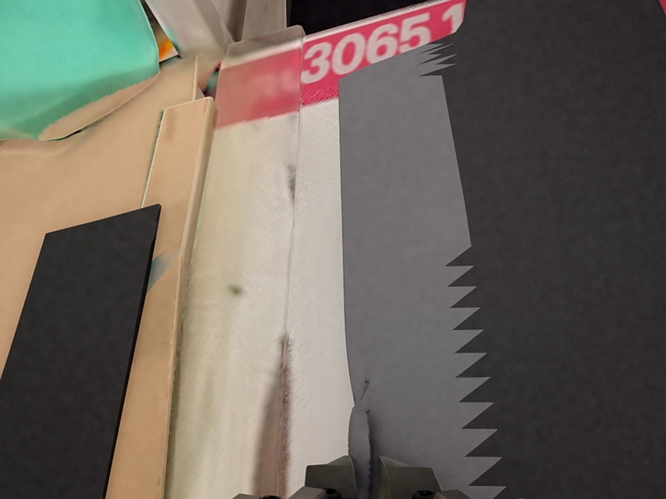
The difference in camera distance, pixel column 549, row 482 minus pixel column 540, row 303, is -0.039 m.
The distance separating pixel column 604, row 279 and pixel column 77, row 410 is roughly 0.249 m.
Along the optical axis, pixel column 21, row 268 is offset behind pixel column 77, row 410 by 0.091 m.
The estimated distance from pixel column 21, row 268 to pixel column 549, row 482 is 0.342 m.
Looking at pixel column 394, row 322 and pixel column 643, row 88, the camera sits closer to pixel column 394, row 322.
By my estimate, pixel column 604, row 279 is 0.268 m from the camera.
